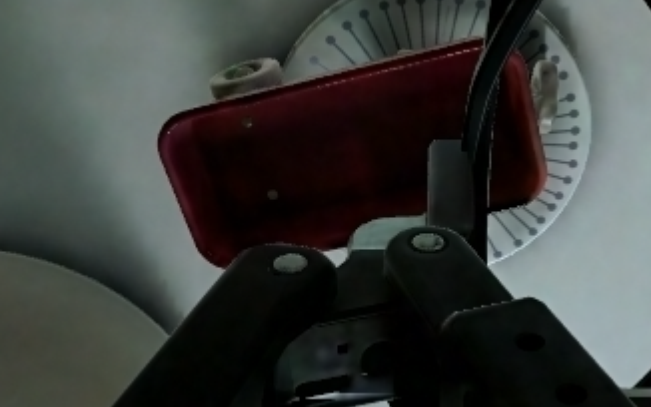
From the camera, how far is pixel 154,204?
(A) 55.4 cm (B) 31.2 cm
(B)
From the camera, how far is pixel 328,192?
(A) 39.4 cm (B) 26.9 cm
(B)
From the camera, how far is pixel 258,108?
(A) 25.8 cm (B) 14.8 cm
(A)
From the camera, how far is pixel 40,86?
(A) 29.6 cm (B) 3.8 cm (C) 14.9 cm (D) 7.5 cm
(A)
